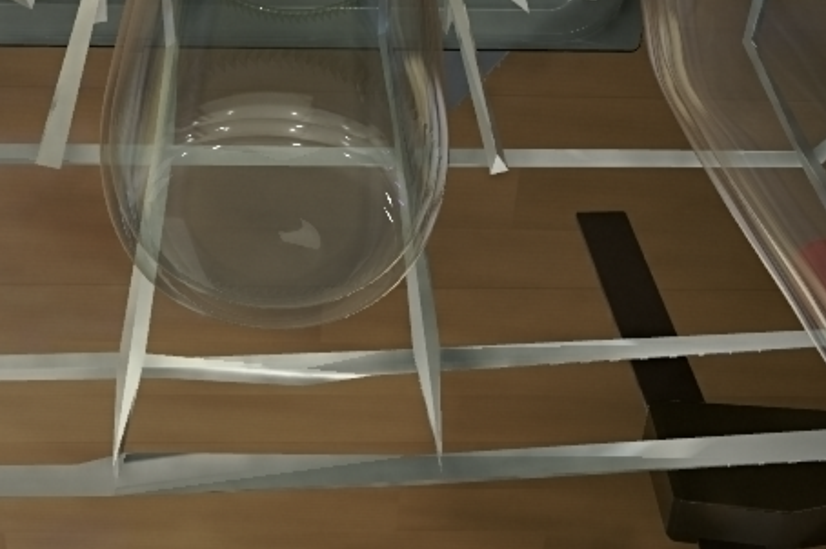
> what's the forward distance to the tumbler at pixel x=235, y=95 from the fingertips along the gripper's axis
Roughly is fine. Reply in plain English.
About 0.12 meters along the axis.
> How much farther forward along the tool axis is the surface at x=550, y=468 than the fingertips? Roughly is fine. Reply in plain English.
0.09 meters forward.
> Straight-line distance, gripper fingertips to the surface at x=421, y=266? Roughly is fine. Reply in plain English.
Distance is 0.16 meters.
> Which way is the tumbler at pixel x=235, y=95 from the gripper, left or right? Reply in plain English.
Left for the tumbler at pixel x=235, y=95.
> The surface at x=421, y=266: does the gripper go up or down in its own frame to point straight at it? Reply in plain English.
Move the gripper down.
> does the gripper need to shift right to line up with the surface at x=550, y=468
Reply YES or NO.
YES
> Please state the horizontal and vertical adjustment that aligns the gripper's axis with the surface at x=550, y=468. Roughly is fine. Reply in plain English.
Move the gripper 0.04 meters right and 0.06 meters down.
